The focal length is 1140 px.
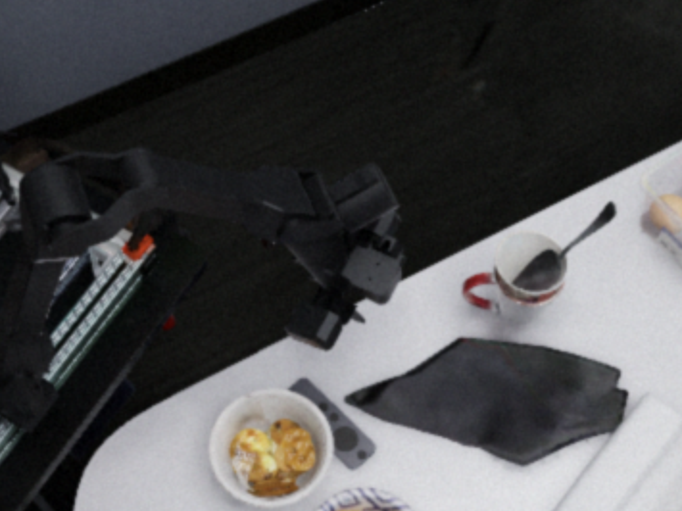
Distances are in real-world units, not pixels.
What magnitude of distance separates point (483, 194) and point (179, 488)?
1290 millimetres

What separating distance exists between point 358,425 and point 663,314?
43.6cm

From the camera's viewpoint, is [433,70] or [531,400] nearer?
[531,400]

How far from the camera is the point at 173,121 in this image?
264.7 cm

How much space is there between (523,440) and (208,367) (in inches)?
41.15

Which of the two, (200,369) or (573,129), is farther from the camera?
(573,129)

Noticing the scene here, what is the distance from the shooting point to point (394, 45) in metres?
2.741

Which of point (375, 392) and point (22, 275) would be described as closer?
point (22, 275)

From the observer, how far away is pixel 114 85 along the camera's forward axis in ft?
8.455

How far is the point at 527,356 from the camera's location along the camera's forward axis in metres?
1.494

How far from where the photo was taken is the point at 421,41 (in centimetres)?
274.5

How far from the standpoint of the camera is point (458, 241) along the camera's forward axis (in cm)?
247.5

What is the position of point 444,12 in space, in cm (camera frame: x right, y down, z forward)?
(24.9, -58.7, 278.6)

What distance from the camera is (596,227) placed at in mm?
1379

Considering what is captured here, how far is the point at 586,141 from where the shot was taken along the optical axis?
2.594 m

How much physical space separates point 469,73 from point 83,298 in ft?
4.911

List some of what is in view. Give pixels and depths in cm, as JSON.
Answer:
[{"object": "white cup", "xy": [513, 252], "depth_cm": 148.0}, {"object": "black cloth", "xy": [552, 396], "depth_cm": 146.4}, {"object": "white mug", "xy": [515, 306], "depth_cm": 144.9}]

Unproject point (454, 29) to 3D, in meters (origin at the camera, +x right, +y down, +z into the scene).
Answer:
(0.270, -0.540, 2.759)
